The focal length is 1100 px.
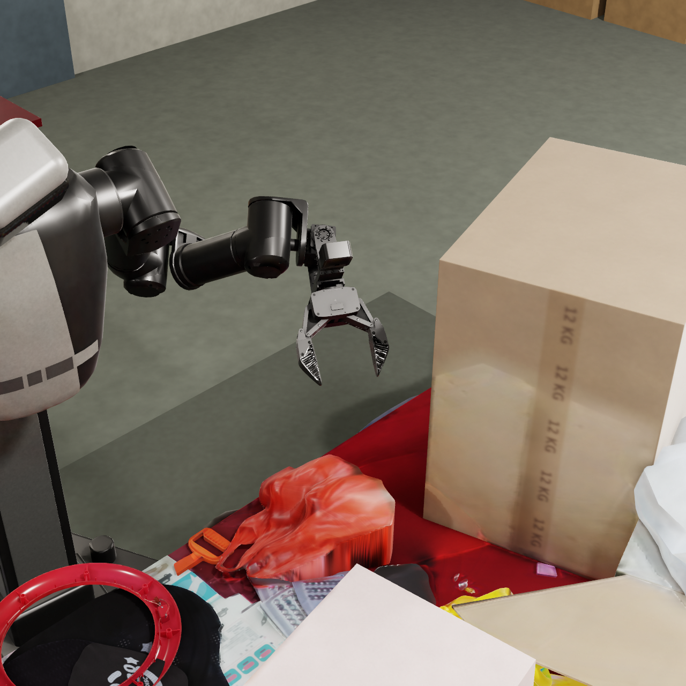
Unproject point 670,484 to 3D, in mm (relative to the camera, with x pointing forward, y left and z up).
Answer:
(1567, -468, -202)

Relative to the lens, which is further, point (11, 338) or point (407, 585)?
point (407, 585)

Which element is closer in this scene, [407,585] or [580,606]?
[580,606]

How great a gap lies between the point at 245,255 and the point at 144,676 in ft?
2.274

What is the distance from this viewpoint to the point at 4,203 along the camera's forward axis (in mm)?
1388

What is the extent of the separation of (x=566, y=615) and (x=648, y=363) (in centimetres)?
36.7

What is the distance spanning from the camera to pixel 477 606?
1540 millimetres

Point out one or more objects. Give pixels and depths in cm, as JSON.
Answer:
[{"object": "orange plastic bag", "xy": [291, 543], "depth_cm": 177.5}, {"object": "red ring", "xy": [113, 573], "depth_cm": 178.2}]

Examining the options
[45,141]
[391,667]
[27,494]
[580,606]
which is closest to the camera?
[391,667]

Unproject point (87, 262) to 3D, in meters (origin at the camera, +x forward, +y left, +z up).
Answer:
(1.601, 0.373, 0.118)

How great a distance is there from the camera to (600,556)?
5.735 ft

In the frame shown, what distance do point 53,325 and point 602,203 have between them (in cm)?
86.8

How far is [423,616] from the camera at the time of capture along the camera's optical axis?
1349 millimetres

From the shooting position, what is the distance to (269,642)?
66.18 inches

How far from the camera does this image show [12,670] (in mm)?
1629

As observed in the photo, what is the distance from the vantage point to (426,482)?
1.852 m

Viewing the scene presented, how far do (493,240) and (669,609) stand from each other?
0.582 metres

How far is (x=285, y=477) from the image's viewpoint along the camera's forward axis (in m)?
1.853
